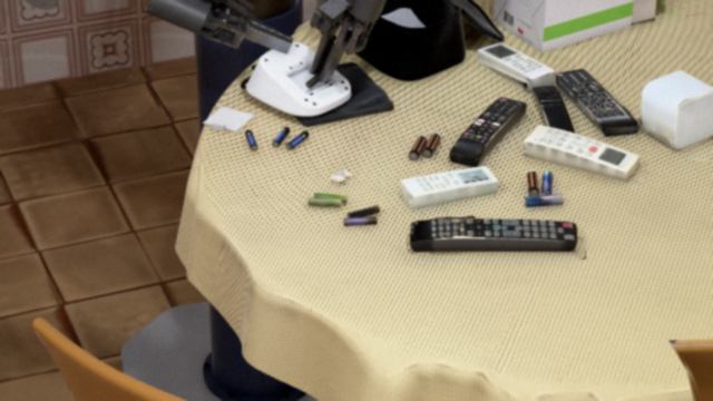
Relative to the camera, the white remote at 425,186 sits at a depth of 2.60 m.
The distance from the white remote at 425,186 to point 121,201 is 1.68 m.
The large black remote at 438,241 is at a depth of 2.49 m.
